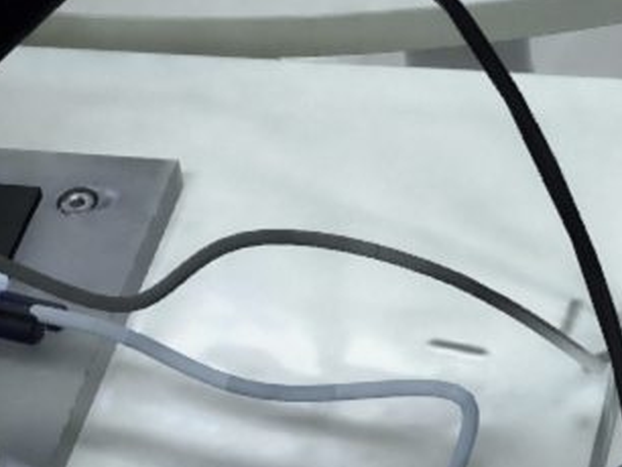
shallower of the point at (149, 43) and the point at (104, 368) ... point at (104, 368)
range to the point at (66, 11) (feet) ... 4
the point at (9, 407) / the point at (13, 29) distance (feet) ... 2
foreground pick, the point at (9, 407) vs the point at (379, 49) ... point at (9, 407)
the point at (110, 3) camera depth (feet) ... 4
